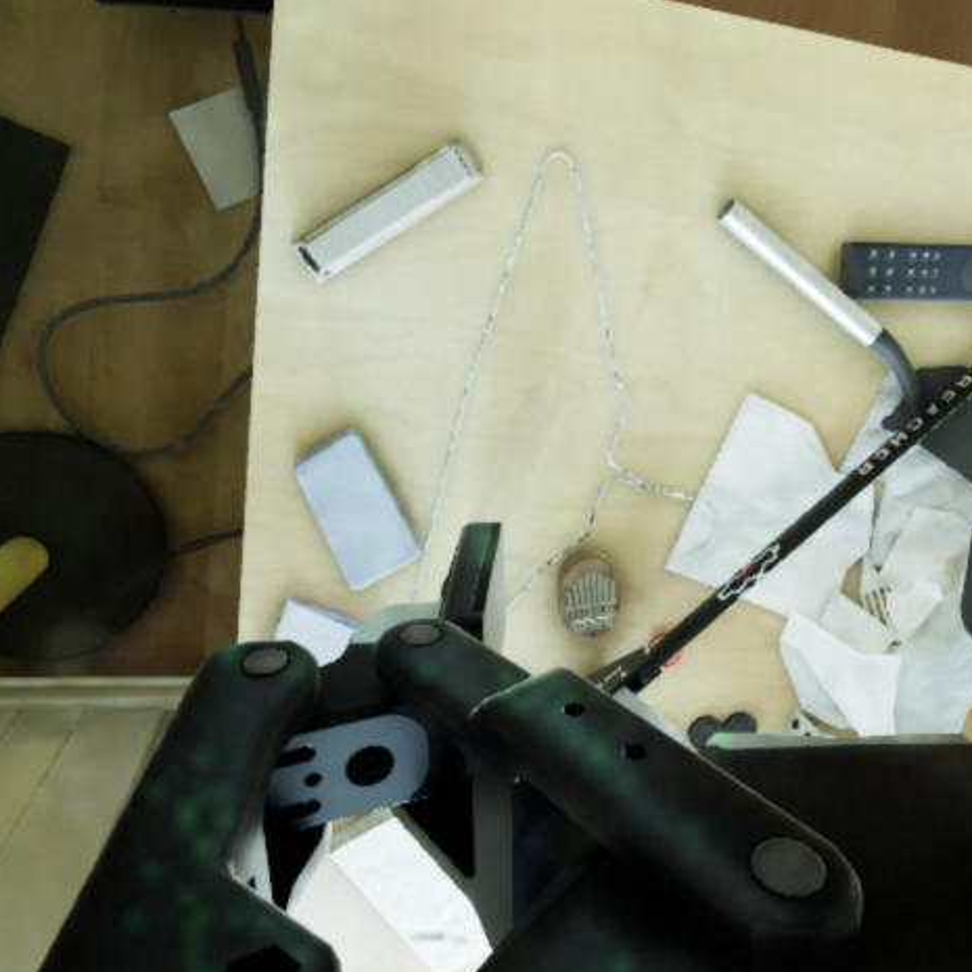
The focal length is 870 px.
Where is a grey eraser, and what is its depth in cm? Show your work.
Location: (339, 483)
Endpoints: (319, 446), (389, 572)
Apparent size = sqrt((389 - 319)^2 + (572 - 446)^2) = 144 px
Physical size ≈ 10.8 cm
Depth = focal length * physical size / apparent size = 870 * 10.8 / 144 = 65.2 cm
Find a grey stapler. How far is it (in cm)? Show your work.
Location: (356, 226)
Endpoints: (303, 263), (471, 157)
Apparent size = sqrt((471 - 303)^2 + (263 - 157)^2) = 199 px
Physical size ≈ 13.7 cm
Depth = focal length * physical size / apparent size = 870 * 13.7 / 199 = 59.9 cm
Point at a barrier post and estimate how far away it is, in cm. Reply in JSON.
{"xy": [47, 565], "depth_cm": 125.6}
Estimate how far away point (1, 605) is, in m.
1.10
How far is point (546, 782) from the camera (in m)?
0.09
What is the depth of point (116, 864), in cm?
7.6
